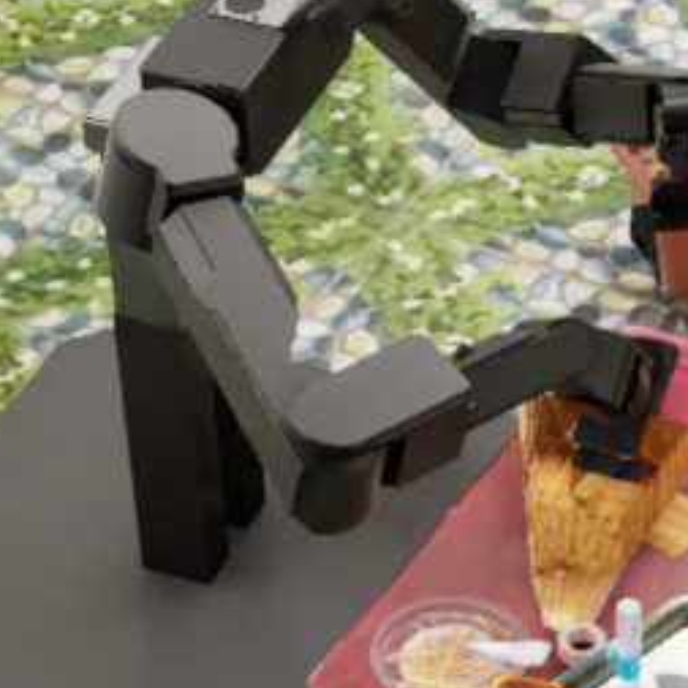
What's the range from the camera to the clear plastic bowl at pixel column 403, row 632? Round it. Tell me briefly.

Looks like 3.8 metres.

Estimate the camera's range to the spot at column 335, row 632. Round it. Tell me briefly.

Approximately 4.1 metres.

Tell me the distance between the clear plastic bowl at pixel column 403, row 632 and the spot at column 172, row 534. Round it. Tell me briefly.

Around 0.5 metres.

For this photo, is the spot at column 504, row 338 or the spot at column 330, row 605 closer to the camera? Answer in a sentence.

It's the spot at column 504, row 338.

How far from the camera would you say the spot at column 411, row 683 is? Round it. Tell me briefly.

About 3.7 metres.

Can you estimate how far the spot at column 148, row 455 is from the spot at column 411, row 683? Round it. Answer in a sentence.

My estimate is 0.5 metres.

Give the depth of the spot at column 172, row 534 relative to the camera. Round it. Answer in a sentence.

It's roughly 4.2 metres from the lens.

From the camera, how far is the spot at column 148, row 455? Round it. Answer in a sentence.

It's roughly 4.1 metres from the lens.

